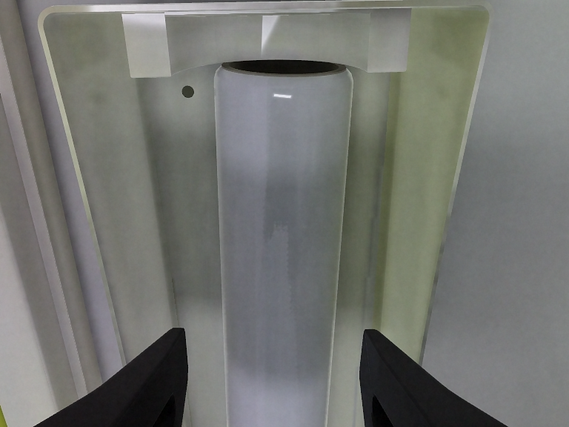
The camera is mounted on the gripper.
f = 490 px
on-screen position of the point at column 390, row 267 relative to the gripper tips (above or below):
above
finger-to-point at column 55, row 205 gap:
100 mm
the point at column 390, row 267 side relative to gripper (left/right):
right
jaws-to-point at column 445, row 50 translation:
40 mm to the right; 63 mm up; 29 mm forward
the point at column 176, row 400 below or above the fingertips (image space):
below
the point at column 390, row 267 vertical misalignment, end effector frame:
13 mm down
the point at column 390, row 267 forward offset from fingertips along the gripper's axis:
56 mm
